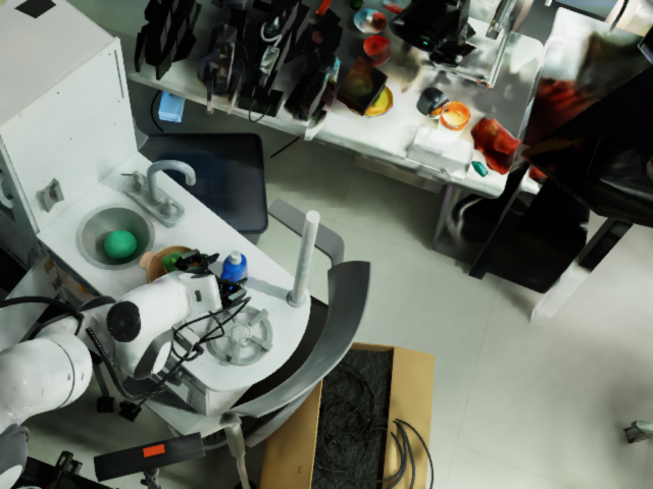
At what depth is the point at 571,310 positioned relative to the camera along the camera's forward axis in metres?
2.893

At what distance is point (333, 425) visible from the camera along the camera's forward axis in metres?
2.297

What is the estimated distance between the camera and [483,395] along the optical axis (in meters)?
2.711

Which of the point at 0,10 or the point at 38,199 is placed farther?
the point at 38,199

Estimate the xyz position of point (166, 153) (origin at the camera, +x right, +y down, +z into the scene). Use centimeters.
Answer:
(-53.2, -30.4, 279.3)

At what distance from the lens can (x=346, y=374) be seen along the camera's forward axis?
2.367m

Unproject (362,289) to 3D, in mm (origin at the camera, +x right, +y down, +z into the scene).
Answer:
(84, 106, 1955)

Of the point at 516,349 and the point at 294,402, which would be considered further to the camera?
the point at 516,349

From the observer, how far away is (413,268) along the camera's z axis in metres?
2.882

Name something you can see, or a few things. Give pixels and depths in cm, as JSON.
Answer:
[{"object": "tap spout", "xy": [158, 166], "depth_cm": 172.9}, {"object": "green toy", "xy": [117, 248], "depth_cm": 181.8}]

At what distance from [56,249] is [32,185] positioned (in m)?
0.176

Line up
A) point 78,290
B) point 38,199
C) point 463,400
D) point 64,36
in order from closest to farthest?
point 64,36 → point 38,199 → point 78,290 → point 463,400

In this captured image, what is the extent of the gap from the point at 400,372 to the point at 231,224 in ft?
2.461

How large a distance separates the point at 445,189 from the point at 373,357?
0.876m

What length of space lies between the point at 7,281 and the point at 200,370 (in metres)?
0.786

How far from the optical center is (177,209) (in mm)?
1847

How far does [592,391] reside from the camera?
9.086ft

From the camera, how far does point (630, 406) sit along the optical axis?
2.763m
